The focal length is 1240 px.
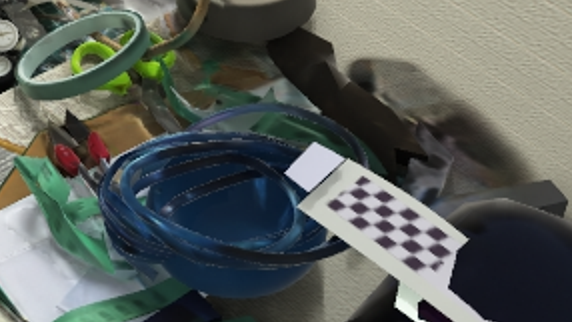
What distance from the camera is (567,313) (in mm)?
539

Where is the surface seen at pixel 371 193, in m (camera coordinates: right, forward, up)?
(0.041, 0.596, -0.015)

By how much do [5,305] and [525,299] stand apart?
268mm

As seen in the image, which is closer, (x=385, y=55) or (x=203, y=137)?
(x=203, y=137)

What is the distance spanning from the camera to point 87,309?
2.055 ft

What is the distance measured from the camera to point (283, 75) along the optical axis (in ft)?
2.569

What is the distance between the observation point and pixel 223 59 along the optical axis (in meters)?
0.790

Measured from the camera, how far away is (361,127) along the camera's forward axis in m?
0.739

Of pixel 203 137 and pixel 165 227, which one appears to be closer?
pixel 165 227

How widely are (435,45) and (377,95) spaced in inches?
2.75

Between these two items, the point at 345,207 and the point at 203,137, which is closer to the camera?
the point at 345,207

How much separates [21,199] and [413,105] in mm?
248

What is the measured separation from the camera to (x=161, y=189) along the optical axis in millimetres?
651

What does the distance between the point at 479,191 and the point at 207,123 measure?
0.522 feet

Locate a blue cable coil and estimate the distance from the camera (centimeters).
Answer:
[221,227], 67.6 centimeters

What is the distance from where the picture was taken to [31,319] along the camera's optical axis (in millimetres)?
631

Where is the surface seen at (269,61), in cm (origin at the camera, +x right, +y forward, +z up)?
(-1.1, 79.2, 6.4)

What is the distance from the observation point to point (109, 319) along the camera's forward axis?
62.3cm
